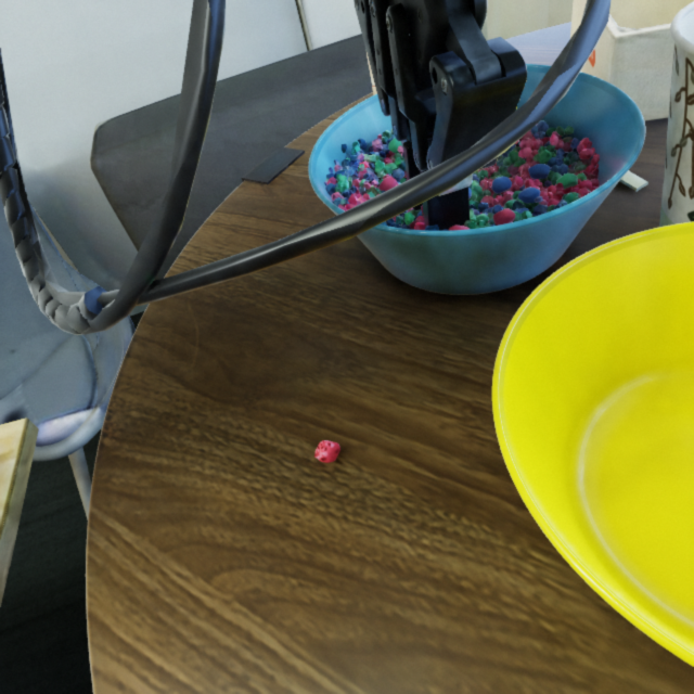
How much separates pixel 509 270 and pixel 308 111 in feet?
3.962

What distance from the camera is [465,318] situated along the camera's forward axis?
0.304 metres

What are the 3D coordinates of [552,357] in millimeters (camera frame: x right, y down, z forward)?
(81, 4, 221)

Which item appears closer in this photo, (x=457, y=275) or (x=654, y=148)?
(x=457, y=275)

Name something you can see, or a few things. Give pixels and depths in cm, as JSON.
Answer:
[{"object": "blue bowl", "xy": [514, 264], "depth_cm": 28.0}]

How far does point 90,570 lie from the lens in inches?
9.62

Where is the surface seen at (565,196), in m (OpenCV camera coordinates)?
(0.112, -0.077, 0.289)

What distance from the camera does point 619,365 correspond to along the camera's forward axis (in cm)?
24.2

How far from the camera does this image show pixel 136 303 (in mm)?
135

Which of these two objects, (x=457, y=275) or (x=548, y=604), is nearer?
(x=548, y=604)

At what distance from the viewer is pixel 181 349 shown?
330mm

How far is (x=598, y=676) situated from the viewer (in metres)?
0.183

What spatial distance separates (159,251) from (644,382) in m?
0.214

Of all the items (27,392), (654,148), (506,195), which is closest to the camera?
(506,195)

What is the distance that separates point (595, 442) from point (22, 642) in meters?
1.547

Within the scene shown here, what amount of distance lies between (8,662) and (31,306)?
0.827 meters

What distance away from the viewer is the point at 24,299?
1229 millimetres

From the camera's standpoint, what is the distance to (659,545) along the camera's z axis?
204mm
